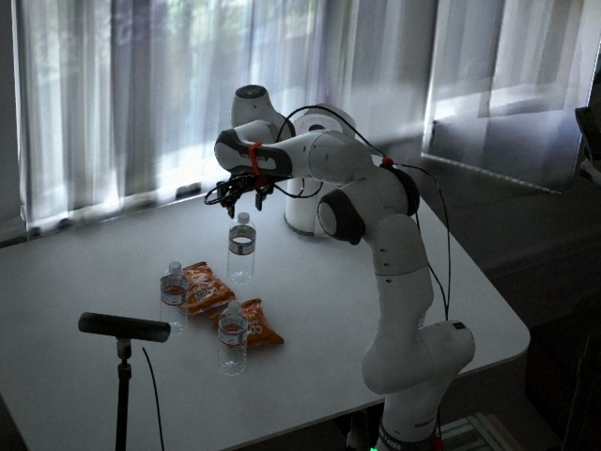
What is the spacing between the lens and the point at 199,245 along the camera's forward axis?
466.7 centimetres

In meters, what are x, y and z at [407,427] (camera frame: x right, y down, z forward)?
(0.221, 0.420, 3.982)

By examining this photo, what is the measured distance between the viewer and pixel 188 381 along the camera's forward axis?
14.174ft

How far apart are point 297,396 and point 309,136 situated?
0.64 metres

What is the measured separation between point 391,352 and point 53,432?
81.6cm

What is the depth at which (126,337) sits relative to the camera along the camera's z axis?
364.1 cm

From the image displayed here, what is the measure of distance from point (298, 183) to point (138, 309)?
497mm

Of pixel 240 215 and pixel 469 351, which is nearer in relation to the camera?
pixel 469 351

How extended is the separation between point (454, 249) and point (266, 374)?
2.124 feet

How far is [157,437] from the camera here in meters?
4.19

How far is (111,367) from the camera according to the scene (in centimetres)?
433.6

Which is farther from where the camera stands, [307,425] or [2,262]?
[2,262]

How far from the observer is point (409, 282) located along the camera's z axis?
3.83 metres

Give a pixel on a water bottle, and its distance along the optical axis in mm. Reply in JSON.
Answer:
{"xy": [242, 256], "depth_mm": 4504}

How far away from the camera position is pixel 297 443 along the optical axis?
520.2cm

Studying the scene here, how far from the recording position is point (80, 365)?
4.33m

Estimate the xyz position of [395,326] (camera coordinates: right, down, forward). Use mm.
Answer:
(191, 203, 3852)
